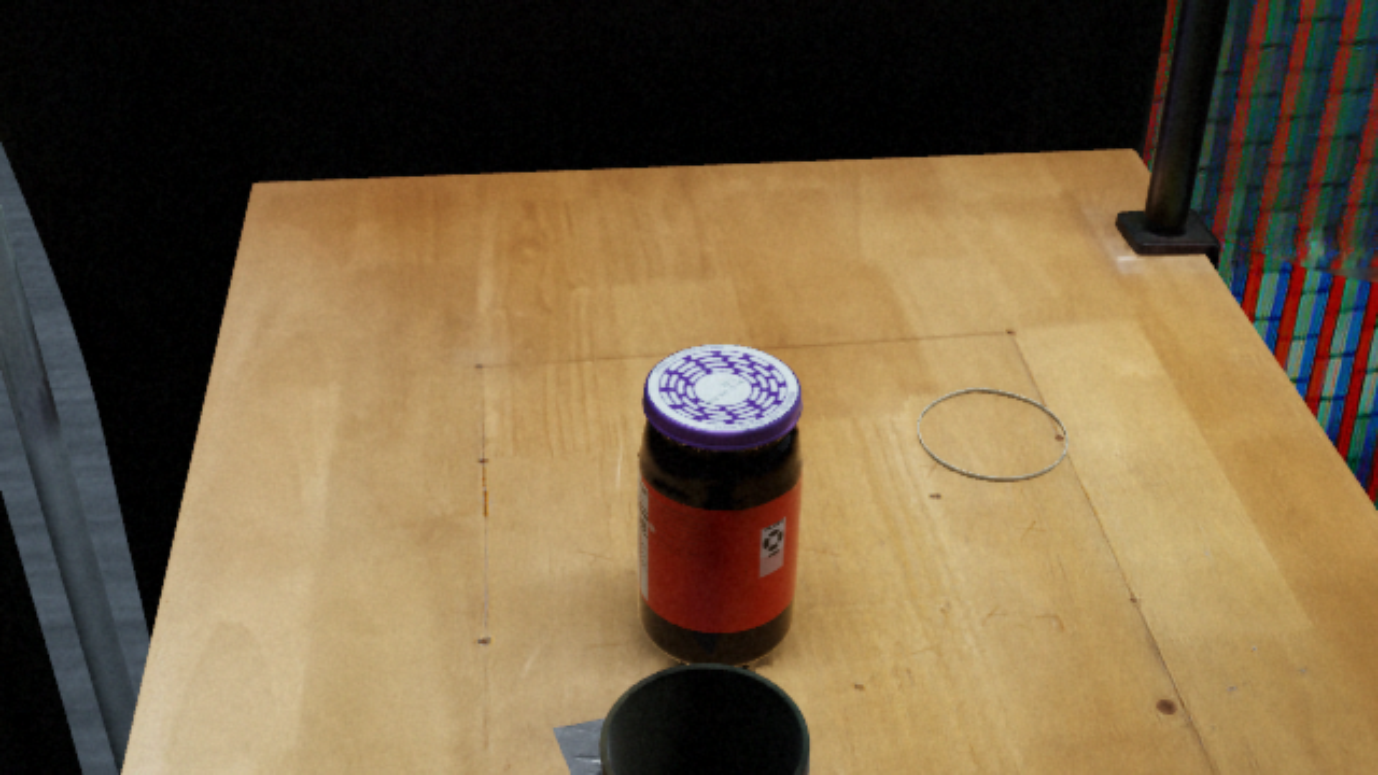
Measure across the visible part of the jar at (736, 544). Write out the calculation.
Actual size ≈ 7.0 cm
Endpoints: (637, 540), (798, 547)
Size in the image = √((798 - 637)² + (547 - 540)²) = 161 px
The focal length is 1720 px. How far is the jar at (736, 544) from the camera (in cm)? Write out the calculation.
Depth = focal length × actual size / size in the image = 1720 × 7.0 / 161 = 74.8 cm
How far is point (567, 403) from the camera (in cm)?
93.3
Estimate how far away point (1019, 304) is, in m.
1.020
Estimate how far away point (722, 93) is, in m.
1.231
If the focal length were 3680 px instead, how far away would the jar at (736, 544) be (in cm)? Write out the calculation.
Depth = focal length × actual size / size in the image = 3680 × 7.0 / 161 = 160.0 cm
